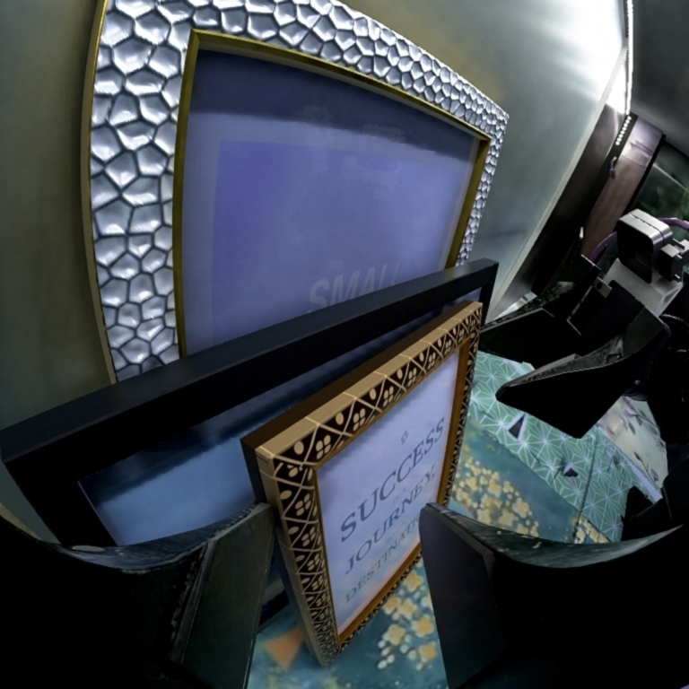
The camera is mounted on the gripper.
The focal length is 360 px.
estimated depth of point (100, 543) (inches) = 3.3
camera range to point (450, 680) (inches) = 2.4
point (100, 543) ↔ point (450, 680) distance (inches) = 4.4
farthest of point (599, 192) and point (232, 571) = point (599, 192)
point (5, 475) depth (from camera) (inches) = 4.0
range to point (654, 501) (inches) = 17.5
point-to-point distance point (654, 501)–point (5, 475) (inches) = 33.5
